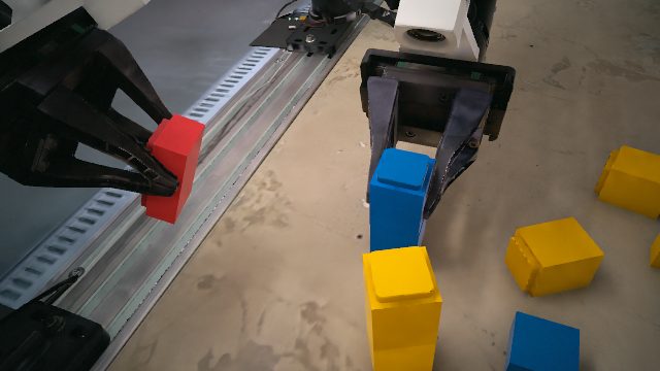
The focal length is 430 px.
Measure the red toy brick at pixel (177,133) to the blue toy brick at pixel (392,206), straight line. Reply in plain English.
I'd say 134 millimeters.
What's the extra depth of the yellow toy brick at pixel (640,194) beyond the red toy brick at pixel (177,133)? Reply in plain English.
Estimated 54 millimeters.
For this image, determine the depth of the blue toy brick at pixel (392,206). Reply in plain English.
Around 257 millimeters.
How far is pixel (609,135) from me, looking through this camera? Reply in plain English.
Estimated at 384 millimeters.
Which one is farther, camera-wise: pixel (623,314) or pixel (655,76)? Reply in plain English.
Pixel (655,76).
